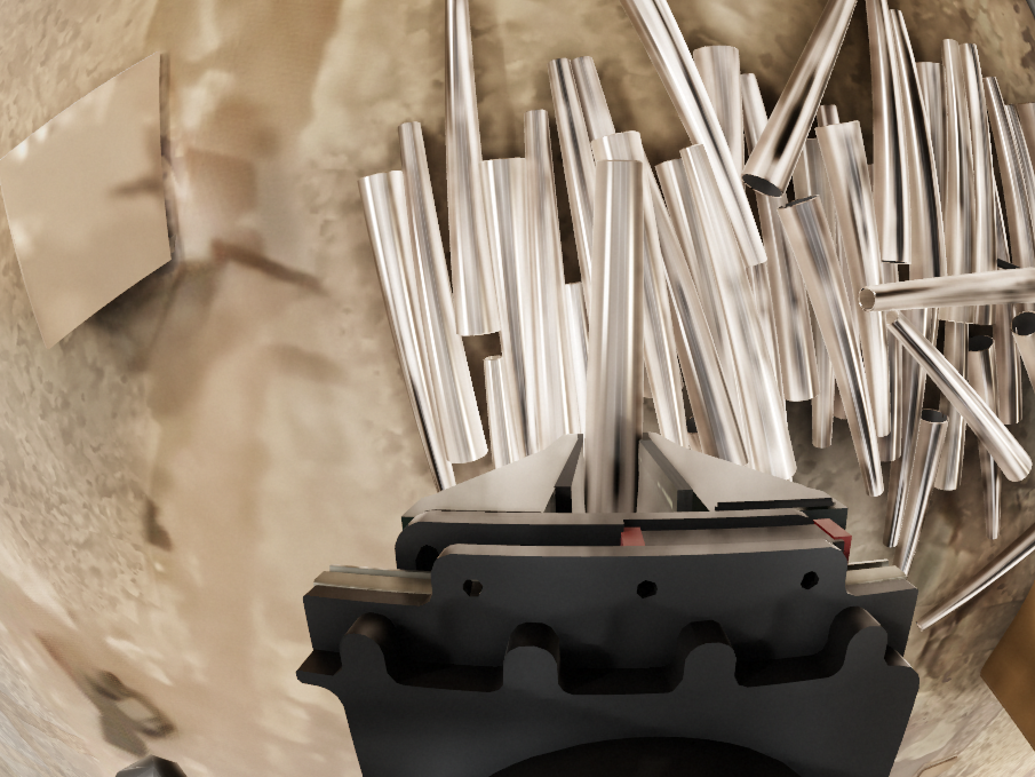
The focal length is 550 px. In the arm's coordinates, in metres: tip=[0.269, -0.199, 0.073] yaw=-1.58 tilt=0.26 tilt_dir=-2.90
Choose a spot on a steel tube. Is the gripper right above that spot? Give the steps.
Steel tube: pixel (966, 589)
Going straight down, the gripper lands at: (586, 370)
Error right in the image: about 0.288 m
Error up in the image: about -0.172 m
Image right, in the arm's axes = (cos(yaw), sin(yaw)) = (cos(-1.58), sin(-1.58)) = (-0.009, -1.000)
Image up, in the arm's axes = (-sin(yaw), cos(yaw)) = (1.000, -0.009)
Move = error right * image right + error up * image up = 0.288 * (-0.009, -1.000) + (-0.172) * (1.000, -0.009) = (-0.175, -0.286) m
Target = tip + move = (0.269, -0.199) + (-0.175, -0.286) = (0.094, -0.485) m
Length of the move = sqrt((-0.175)^2 + (-0.286)^2) = 0.335 m
Lined up (within 0.02 m)? 0.335 >= 0.02, so no
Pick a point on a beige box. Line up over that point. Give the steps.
Beige box: pixel (81, 256)
Going straight down, the gripper lands at: (586, 370)
Error right in the image: about -0.277 m
Error up in the image: about 0.078 m
Image right, in the arm's axes = (cos(yaw), sin(yaw)) = (cos(-1.58), sin(-1.58)) = (-0.009, -1.000)
Image up, in the arm's axes = (-sin(yaw), cos(yaw)) = (1.000, -0.009)
Move = error right * image right + error up * image up = -0.277 * (-0.009, -1.000) + 0.078 * (1.000, -0.009) = (0.080, 0.276) m
Target = tip + move = (0.269, -0.199) + (0.080, 0.276) = (0.349, 0.077) m
Length of the move = sqrt(0.080^2 + 0.276^2) = 0.287 m
Lined up to begin with (within 0.02 m)? 0.287 >= 0.02, so no
